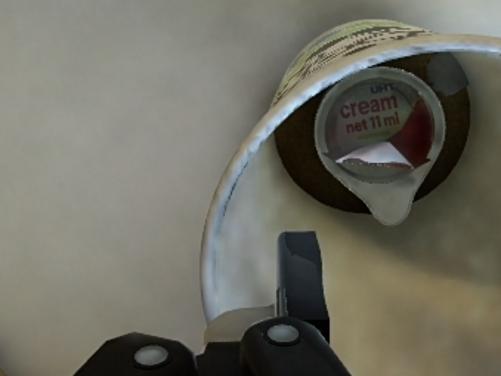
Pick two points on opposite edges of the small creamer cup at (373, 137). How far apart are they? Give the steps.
Real size ≈ 3.6 cm
Edge pixels: (348, 187), (407, 72)
Apparent size = √((407 - 348)² + (187 - 72)²) = 129 px
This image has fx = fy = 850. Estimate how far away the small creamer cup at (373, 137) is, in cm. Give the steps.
Distance = focal length × real size / apparent size = 850 × 3.6 / 129 = 23.7 cm
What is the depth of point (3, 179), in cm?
27.2
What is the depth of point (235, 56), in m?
0.261
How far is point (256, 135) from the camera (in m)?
0.148
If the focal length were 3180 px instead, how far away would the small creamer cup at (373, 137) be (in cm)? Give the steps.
Distance = focal length × real size / apparent size = 3180 × 3.6 / 129 = 88.7 cm
